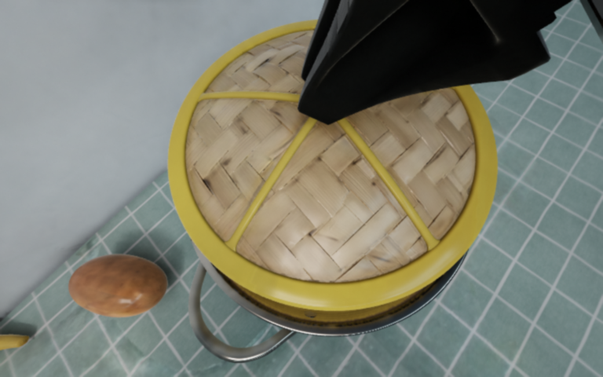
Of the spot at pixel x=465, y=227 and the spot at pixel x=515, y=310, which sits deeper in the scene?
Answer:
spot at pixel x=515, y=310
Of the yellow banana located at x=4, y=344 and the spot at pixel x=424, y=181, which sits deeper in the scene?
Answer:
yellow banana located at x=4, y=344
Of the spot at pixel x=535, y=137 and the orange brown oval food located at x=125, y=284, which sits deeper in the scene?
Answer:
spot at pixel x=535, y=137
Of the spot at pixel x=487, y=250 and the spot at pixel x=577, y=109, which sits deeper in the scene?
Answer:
spot at pixel x=577, y=109
